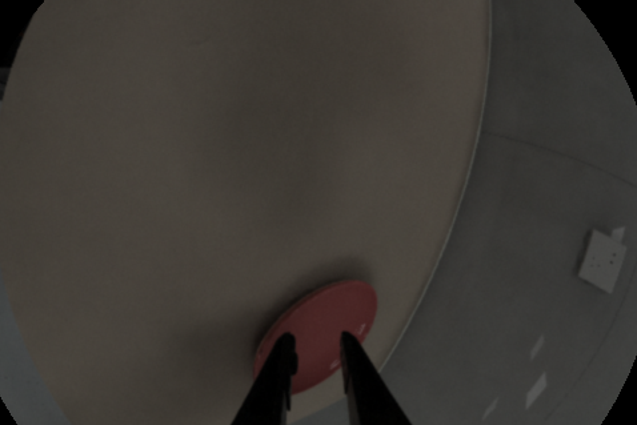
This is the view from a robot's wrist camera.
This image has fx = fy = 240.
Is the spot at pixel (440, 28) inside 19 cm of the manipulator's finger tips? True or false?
false
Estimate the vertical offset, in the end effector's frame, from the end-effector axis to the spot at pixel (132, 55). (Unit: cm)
up 15.0 cm
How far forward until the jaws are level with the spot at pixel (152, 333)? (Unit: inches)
1.1 in
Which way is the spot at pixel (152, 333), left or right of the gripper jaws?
left
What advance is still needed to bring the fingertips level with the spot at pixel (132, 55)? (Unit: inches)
0.5 in
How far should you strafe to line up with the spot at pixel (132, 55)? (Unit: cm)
left 9.9 cm
